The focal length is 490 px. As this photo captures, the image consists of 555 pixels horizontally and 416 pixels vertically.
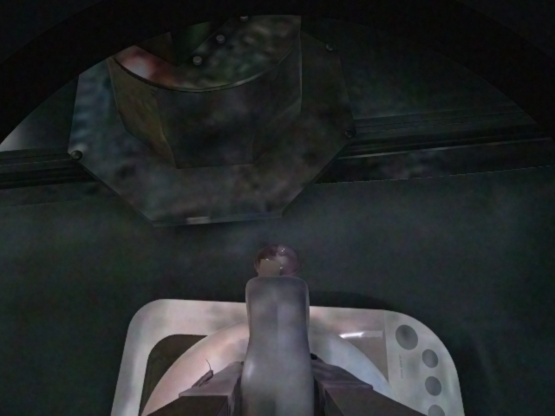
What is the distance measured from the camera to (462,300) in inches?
12.40

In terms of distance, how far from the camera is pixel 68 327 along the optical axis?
0.300 metres

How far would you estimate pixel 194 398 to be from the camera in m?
0.118

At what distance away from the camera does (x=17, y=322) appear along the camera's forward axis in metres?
0.300

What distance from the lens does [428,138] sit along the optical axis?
36.5cm

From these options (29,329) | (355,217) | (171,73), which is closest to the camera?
(171,73)

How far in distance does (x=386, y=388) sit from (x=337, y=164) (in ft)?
0.653

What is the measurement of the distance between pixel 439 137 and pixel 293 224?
12.9cm

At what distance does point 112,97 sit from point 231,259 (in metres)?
0.155

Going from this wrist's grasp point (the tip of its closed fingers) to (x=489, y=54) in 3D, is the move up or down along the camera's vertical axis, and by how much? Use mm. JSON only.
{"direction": "up", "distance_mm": 58}

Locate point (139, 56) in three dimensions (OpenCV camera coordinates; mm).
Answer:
(-81, -88, 284)

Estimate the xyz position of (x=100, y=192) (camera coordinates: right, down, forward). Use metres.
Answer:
(-0.128, -0.011, 0.350)

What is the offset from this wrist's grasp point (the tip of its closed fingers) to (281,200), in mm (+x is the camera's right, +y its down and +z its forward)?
(3, -57, 179)

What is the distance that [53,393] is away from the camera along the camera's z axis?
0.280 meters

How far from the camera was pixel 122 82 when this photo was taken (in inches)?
11.59

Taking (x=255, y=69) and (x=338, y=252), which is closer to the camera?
(x=255, y=69)

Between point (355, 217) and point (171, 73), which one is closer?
point (171, 73)

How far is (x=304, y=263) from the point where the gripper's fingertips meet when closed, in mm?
184

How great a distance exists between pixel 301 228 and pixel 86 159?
0.513 feet

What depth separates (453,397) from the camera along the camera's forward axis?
26.4cm

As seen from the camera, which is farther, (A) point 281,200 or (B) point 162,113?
(A) point 281,200

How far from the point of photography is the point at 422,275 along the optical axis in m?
0.323

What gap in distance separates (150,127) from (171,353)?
0.141 meters

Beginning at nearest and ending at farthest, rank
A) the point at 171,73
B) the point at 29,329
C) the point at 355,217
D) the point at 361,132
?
1. the point at 171,73
2. the point at 29,329
3. the point at 355,217
4. the point at 361,132

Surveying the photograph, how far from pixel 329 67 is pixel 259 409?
1.026ft

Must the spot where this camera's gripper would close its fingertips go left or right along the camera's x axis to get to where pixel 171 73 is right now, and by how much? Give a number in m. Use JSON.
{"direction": "left", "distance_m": 0.060}

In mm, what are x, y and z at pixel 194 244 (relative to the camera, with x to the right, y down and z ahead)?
(-56, 25, 330)
